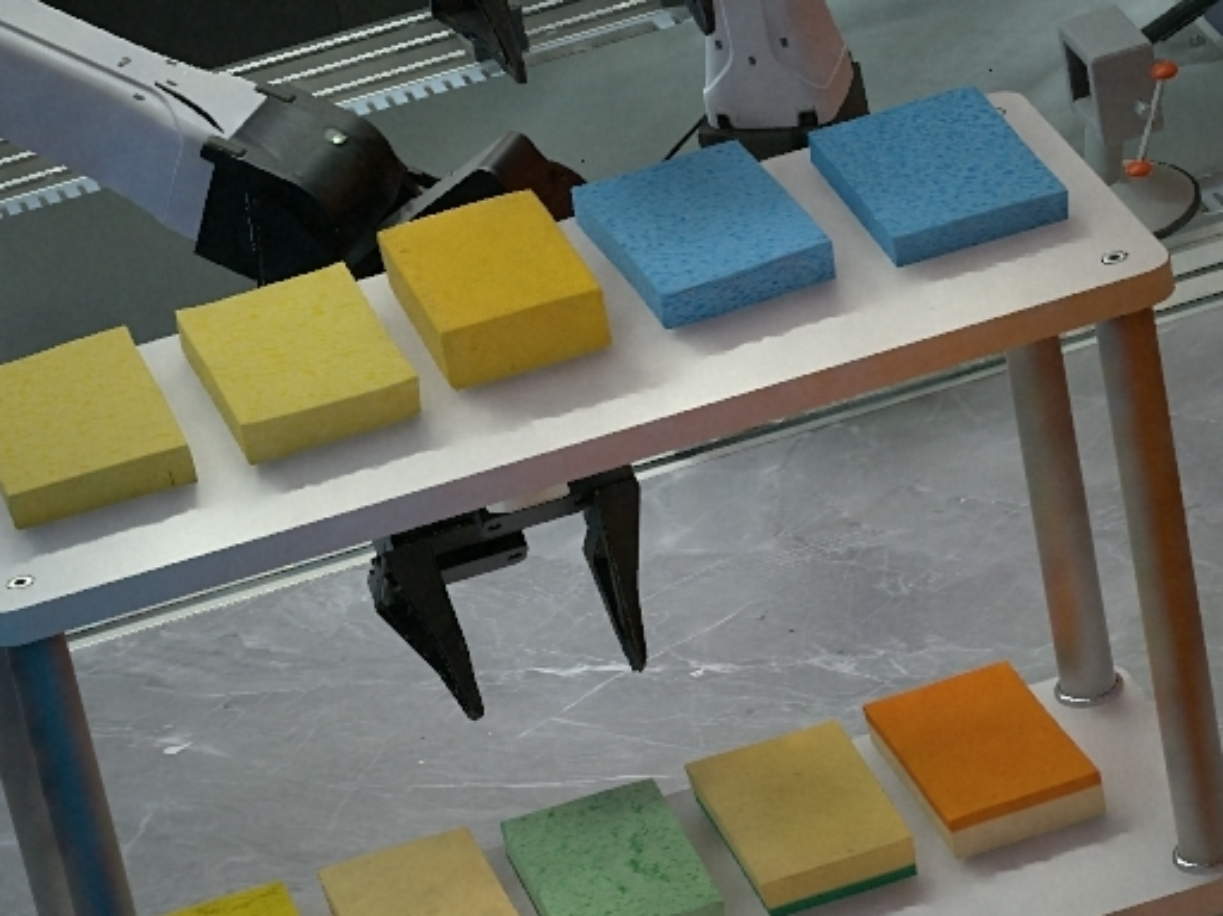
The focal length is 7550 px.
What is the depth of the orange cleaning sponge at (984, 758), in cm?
331.1
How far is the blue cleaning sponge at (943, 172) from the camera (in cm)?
313.0
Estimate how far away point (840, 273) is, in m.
3.070
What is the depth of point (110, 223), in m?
4.034
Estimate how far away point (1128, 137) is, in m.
3.806
